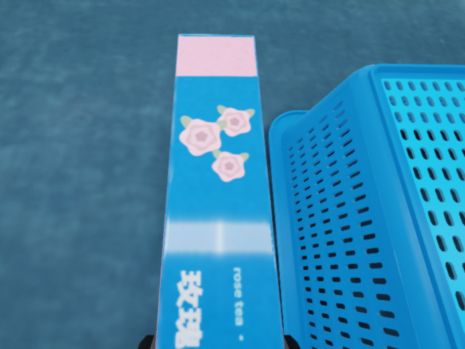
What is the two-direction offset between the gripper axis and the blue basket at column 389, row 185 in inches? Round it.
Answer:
4 in right / 3 in up
